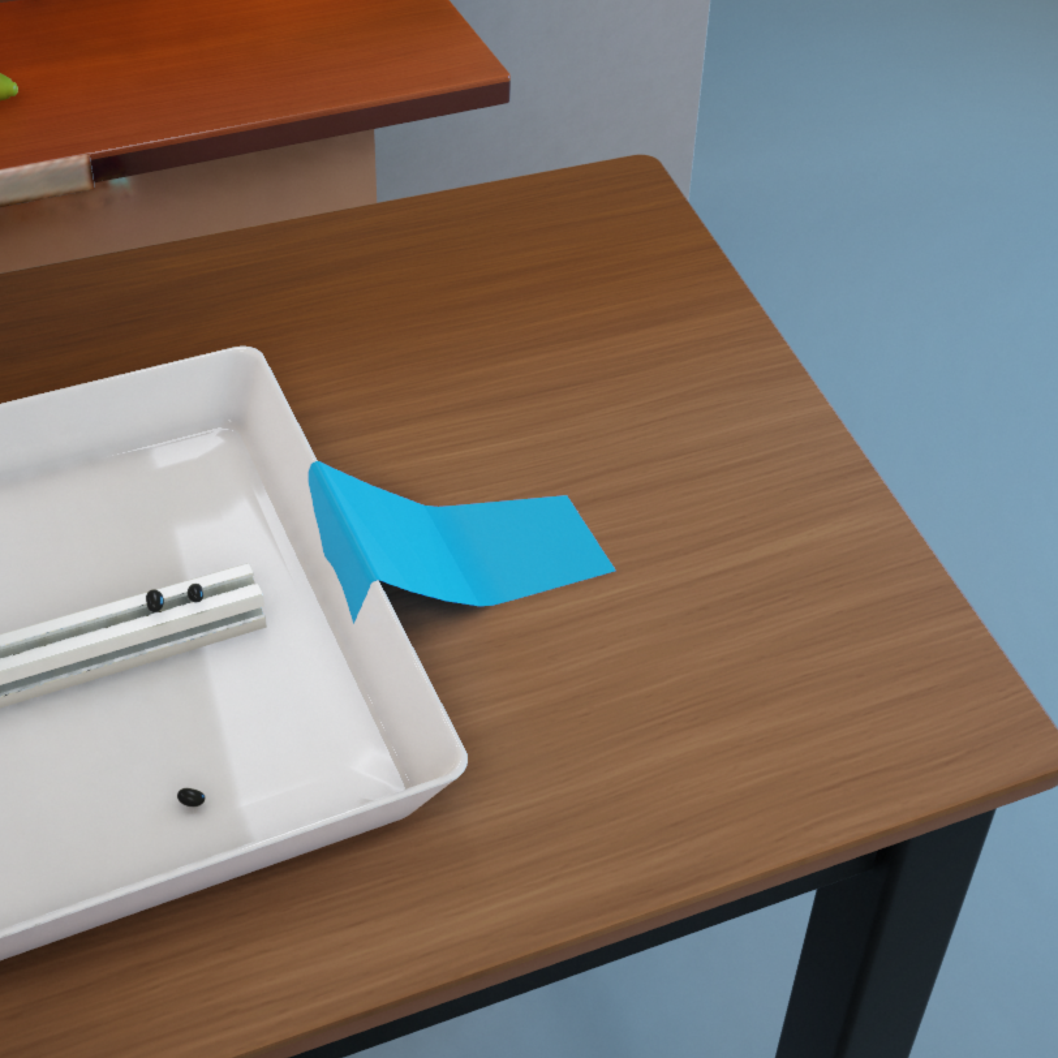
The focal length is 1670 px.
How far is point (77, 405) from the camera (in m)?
0.740
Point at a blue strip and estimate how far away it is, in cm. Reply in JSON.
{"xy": [441, 551], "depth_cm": 71.0}
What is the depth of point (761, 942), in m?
1.405
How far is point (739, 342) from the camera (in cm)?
83.5
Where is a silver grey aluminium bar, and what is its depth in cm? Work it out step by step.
Position in the image: (41, 671)
Opposite edges: (95, 607), (115, 673)
Span in pixels = √((115 - 95)² + (673 - 607)²) = 69 px
Real span ≈ 2.7 cm
Distance from the camera = focal length · real span / span in pixels = 1670 · 2.7 / 69 = 65.3 cm
